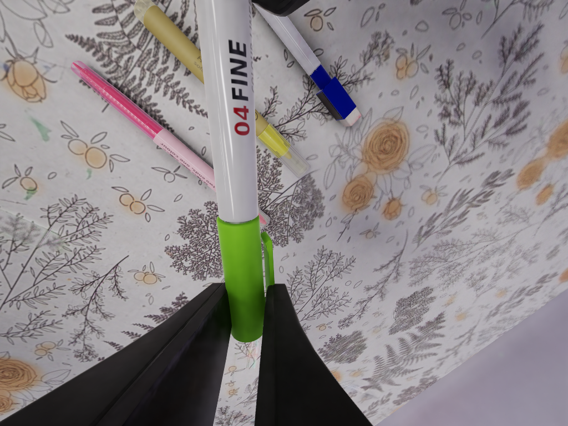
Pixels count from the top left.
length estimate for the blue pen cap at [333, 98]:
0.040 meters
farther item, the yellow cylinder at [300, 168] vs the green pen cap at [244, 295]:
the yellow cylinder
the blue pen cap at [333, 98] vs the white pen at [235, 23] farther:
the blue pen cap
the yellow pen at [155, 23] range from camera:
0.098 meters
